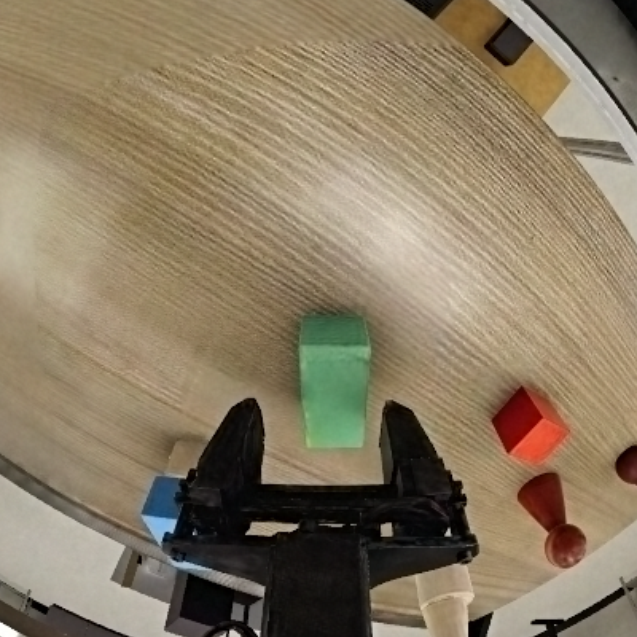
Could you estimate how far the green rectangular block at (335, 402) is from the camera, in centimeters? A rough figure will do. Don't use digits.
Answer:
Sixteen centimetres
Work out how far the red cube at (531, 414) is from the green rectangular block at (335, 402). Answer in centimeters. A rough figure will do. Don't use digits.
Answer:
Eleven centimetres
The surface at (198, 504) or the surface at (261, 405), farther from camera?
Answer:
The surface at (261, 405)
